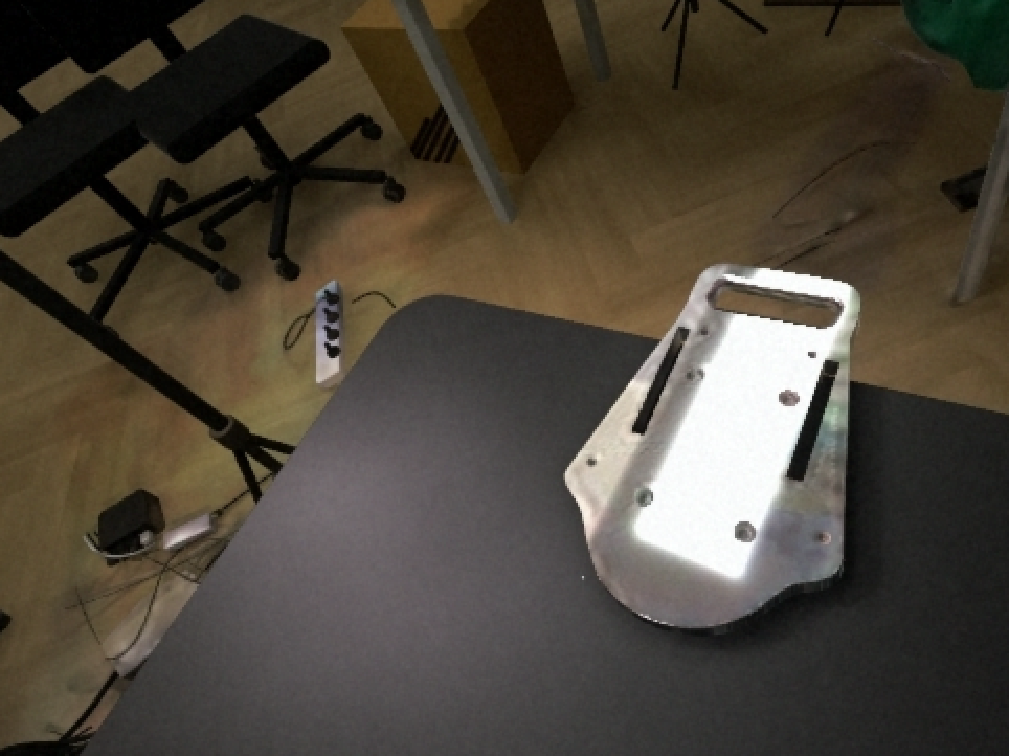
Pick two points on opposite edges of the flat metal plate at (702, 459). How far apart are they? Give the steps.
Physical size ~ 17.3 cm
Edges: (588, 440), (845, 458)
Apparent size = sqrt((845 - 588)**2 + (458 - 440)**2) = 258 px
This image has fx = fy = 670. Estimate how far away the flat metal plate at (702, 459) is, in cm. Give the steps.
Depth = focal length * physical size / apparent size = 670 * 17.3 / 258 = 44.9 cm
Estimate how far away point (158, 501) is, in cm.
159.3
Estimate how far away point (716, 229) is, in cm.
163.6
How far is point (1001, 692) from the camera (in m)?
0.35
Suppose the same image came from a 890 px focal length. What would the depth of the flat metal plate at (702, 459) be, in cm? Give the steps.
Depth = focal length * physical size / apparent size = 890 * 17.3 / 258 = 59.7 cm
